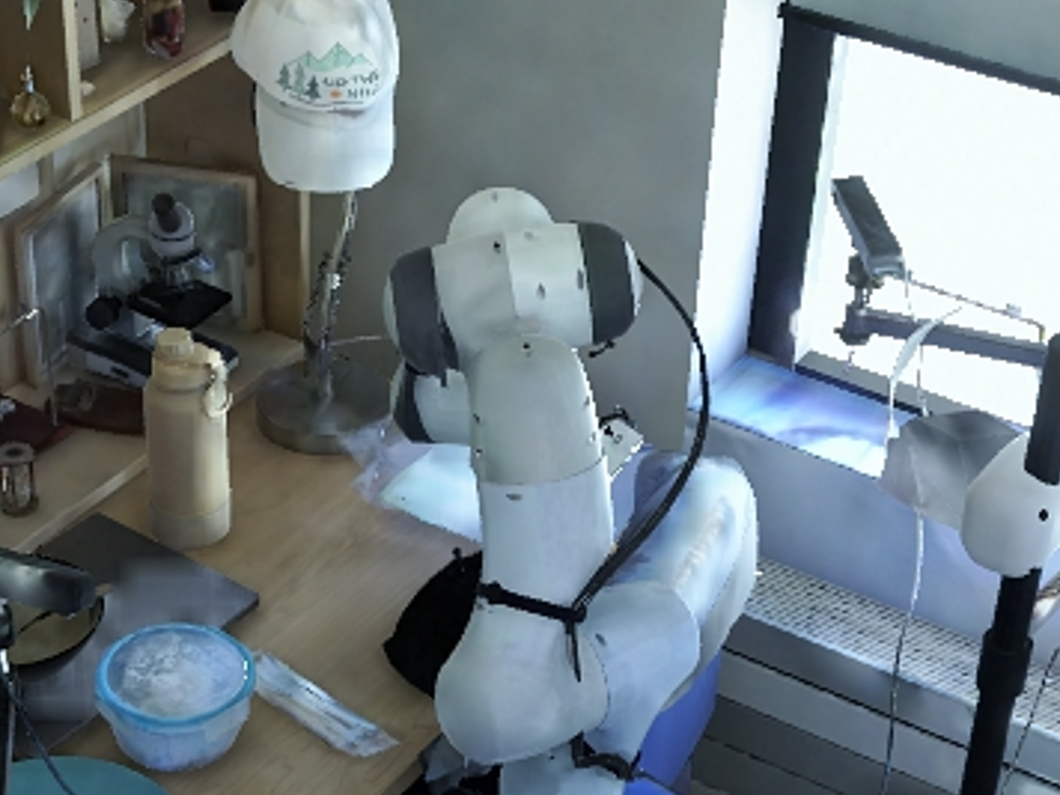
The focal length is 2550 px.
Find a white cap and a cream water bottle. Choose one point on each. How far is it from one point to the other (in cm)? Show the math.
White cap: pixel (290, 25), depth ≈ 271.4 cm
Cream water bottle: pixel (192, 465), depth ≈ 286.5 cm
Gap across the image ≈ 47.7 cm
Depth gap = 286.5 − 271.4 = 15.1 cm
Distance = √(gap across the image² + depth gap²) = √(47.7² + 15.1²) = 50.0 cm
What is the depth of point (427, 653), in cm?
275.1
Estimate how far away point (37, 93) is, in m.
2.704
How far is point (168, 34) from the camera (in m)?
2.827
